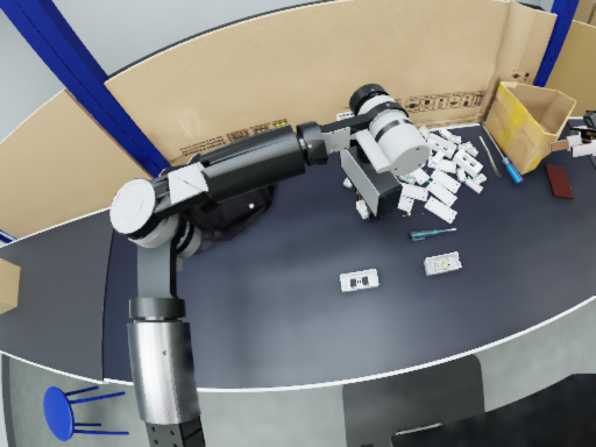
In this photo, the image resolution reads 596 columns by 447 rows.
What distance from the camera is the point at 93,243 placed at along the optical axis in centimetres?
80.2

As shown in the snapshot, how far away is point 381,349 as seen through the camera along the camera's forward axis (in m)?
0.524

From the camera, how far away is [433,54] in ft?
1.667

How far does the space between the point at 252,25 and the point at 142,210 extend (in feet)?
1.280

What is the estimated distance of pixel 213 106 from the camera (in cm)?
59.7

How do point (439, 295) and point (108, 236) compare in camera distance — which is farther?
point (108, 236)

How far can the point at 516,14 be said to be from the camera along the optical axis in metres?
0.380

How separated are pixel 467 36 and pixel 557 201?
1.662 ft

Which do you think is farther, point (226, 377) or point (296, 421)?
point (296, 421)

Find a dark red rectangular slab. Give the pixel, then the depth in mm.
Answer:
[557,189], 554 mm

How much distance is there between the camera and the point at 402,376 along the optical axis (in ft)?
2.766

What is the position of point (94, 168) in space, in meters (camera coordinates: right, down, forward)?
(-0.607, -0.165, 0.681)

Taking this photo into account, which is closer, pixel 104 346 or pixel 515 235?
pixel 515 235

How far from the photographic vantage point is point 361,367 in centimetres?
51.7

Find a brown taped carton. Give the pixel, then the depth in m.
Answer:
(543, 122), 0.629 m

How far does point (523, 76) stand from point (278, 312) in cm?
87.6

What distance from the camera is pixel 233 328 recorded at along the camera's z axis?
60.2 cm

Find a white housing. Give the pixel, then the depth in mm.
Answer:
(371, 278), 589 mm

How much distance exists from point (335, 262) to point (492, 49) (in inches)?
25.82

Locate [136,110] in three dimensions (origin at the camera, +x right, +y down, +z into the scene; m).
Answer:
(-0.381, -0.268, 0.555)
